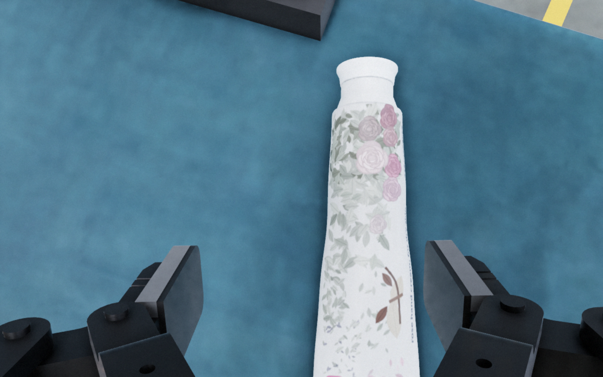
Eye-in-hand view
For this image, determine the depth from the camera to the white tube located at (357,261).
229 millimeters
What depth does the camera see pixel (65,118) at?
279 millimeters
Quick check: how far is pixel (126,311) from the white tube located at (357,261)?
137 millimeters
